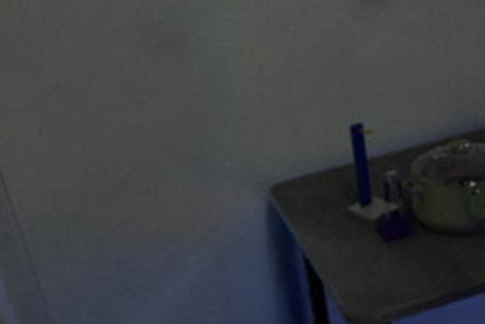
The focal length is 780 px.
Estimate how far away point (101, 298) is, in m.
2.29
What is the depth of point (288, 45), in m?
2.14
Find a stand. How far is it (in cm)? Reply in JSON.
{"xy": [365, 209], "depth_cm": 199.1}
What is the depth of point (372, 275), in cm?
172.3
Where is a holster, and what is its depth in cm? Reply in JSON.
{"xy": [387, 231], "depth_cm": 184.3}
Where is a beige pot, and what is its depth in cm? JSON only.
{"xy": [446, 214], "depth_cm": 178.3}
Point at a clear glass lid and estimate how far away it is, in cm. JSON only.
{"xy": [462, 170], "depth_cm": 176.5}
